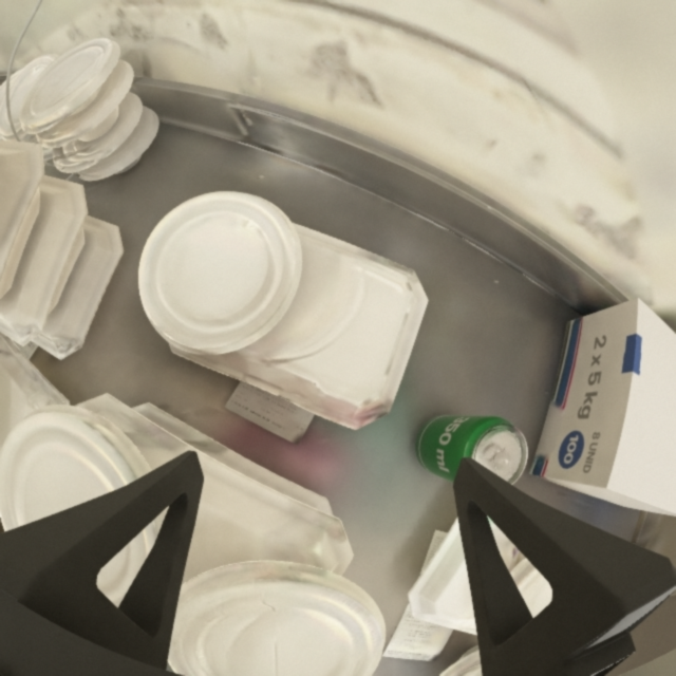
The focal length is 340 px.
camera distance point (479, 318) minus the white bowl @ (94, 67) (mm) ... 187
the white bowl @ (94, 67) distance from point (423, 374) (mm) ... 492
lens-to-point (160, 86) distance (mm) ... 331
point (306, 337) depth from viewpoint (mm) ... 282
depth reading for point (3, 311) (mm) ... 195
